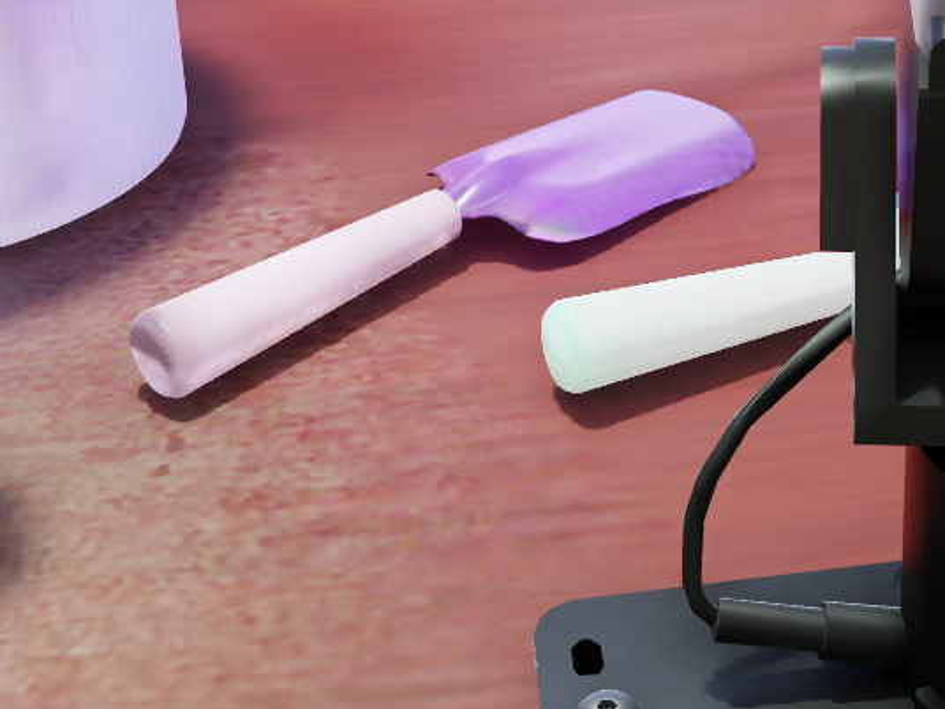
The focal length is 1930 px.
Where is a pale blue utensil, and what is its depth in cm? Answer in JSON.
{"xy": [672, 335], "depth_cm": 49.7}
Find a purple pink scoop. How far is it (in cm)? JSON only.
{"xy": [644, 156], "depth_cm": 59.7}
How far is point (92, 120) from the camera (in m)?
0.585
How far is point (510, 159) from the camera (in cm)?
57.9
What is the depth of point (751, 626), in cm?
36.2
